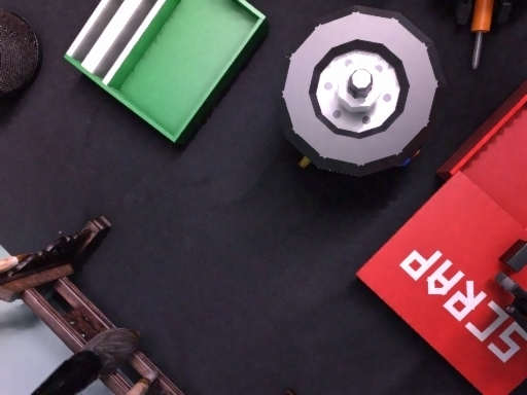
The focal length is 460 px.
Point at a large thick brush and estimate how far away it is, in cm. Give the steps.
Location: (109, 353)
Endpoints: (76, 352), (96, 379)
Size in the image = sqrt((96 - 76)^2 + (379 - 352)^2) = 34 px
True size ≈ 2.4 cm
Distance = focal length * true size / size in the image = 460 * 2.4 / 34 = 32.5 cm
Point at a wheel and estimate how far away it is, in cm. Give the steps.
Location: (326, 127)
Endpoints: (278, 115), (440, 65)
Size in the image = sqrt((440 - 278)^2 + (115 - 65)^2) = 170 px
True size ≈ 11.4 cm
Distance = focal length * true size / size in the image = 460 * 11.4 / 170 = 30.8 cm
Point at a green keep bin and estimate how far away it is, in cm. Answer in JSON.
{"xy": [194, 57], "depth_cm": 43.8}
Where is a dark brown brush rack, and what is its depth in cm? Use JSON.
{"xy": [30, 277], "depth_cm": 39.2}
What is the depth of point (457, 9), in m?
0.407
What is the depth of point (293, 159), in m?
0.445
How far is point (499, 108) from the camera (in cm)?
41.1
